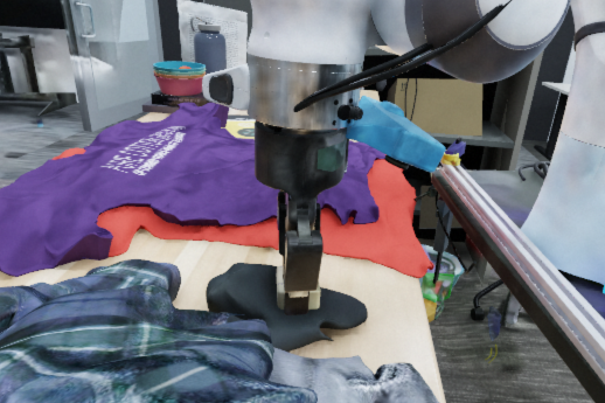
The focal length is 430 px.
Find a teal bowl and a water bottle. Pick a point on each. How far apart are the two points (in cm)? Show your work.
Teal bowl: pixel (173, 65), depth ≈ 111.8 cm
Water bottle: pixel (208, 50), depth ≈ 118.6 cm
Difference in the image plane ≈ 9.3 cm
Depth difference = 118.6 − 111.8 = 6.8 cm
Total distance = √(difference in the image plane² + depth difference²) = √(9.3² + 6.8²) = 11.5 cm
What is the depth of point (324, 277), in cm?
49.4
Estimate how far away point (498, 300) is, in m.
2.15
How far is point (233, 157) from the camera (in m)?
0.77
